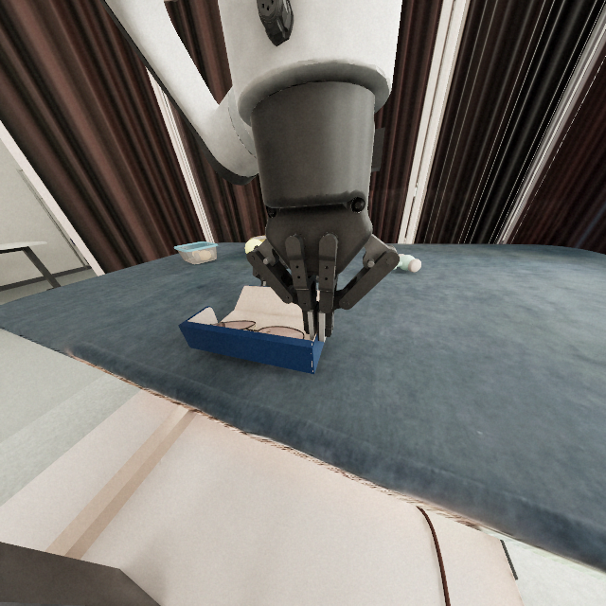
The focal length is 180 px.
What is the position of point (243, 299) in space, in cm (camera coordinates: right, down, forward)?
(-10.5, -0.6, 31.2)

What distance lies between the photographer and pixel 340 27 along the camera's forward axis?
6.6cm

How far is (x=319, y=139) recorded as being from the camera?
0.085 m

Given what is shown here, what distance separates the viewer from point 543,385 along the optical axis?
0.567 feet

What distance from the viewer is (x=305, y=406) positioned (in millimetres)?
171

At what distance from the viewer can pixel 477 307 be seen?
0.297 metres

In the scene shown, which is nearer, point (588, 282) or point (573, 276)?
point (588, 282)

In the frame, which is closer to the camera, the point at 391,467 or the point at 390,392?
the point at 391,467

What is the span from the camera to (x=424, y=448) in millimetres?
137

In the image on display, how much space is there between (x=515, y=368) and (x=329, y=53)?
30.4 cm

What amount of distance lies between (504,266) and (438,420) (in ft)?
1.717

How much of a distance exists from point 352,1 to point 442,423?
0.251 meters

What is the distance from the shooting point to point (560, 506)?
10.8cm

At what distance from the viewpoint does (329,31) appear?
6.6cm

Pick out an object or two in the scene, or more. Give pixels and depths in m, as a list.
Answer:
- clear plastic container (187, 256): 0.653 m

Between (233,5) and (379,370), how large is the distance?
263 millimetres

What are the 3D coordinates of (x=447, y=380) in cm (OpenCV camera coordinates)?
(15.2, 8.1, 18.5)
